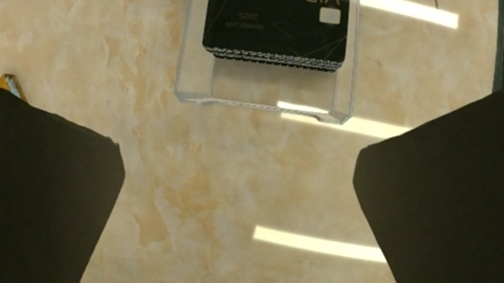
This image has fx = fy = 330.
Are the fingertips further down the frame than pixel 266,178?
No.
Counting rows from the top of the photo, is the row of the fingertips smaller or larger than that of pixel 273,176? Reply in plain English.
The row number is smaller for the fingertips.
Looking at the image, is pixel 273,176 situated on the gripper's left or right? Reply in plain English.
Relative to the end effector, pixel 273,176 falls on the right.
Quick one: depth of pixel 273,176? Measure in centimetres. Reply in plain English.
Pixel 273,176 is at a depth of 22.8 cm.
